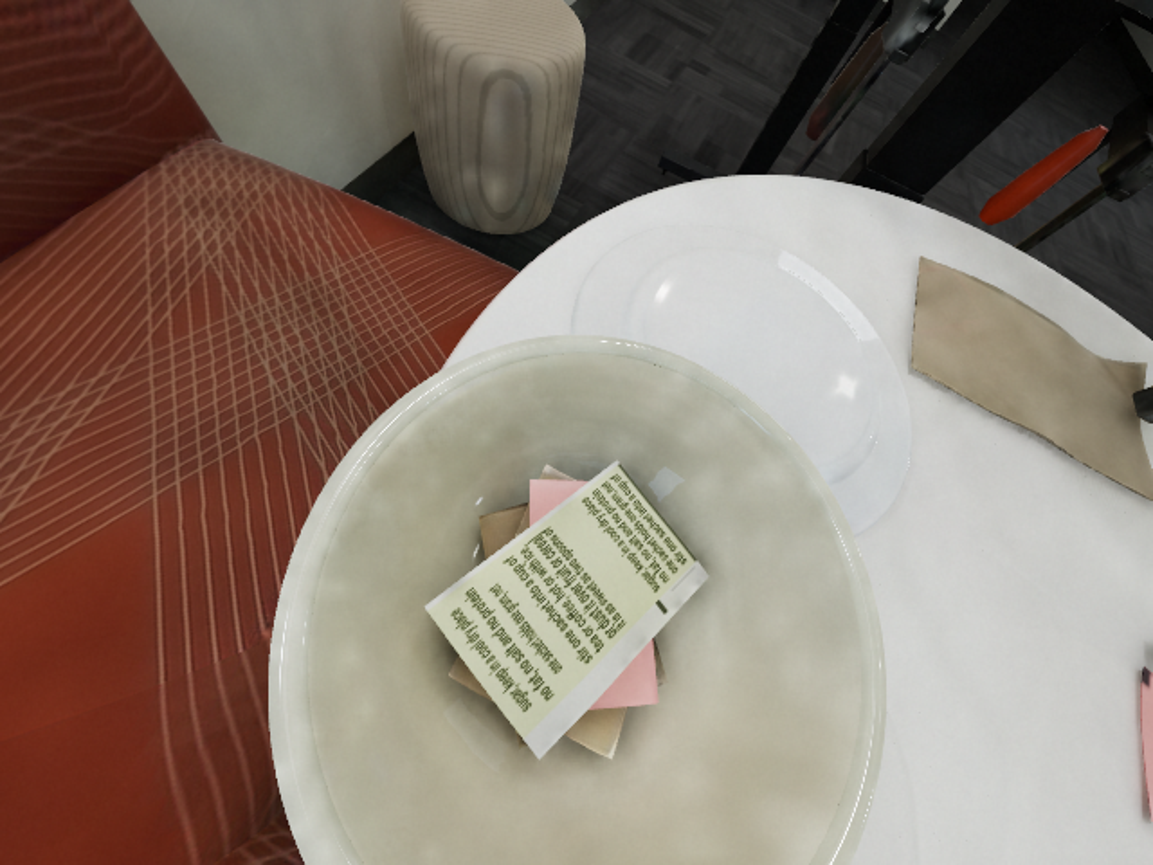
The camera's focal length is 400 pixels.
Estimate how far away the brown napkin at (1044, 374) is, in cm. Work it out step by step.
Physical size ≈ 16.5 cm
Opposite edges: (915, 304), (1140, 427)
Size in the image = sqrt((1140 - 915)^2 + (427 - 304)^2) = 256 px
Distance from the camera = focal length * physical size / size in the image = 400 * 16.5 / 256 = 25.8 cm
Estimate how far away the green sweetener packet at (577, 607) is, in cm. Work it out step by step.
Physical size ≈ 6.7 cm
Opposite edges: (481, 682), (675, 533)
Size in the image = sqrt((675 - 481)^2 + (682 - 533)^2) = 245 px
Distance from the camera = focal length * physical size / size in the image = 400 * 6.7 / 245 = 10.9 cm
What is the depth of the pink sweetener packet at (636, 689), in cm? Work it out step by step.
Physical size ≈ 1.1 cm
Opposite edges: (619, 674), (653, 704)
Size in the image = sqrt((653 - 619)^2 + (704 - 674)^2) = 45 px
Distance from the camera = focal length * physical size / size in the image = 400 * 1.1 / 45 = 9.8 cm
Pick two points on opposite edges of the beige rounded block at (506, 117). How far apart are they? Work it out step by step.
Physical size ≈ 39.9 cm
Opposite edges: (413, 117), (576, 117)
Size in the image = 576 - 413 = 163 px
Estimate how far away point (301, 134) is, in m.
0.841
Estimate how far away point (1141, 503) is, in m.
0.229
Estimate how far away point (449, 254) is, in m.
0.536
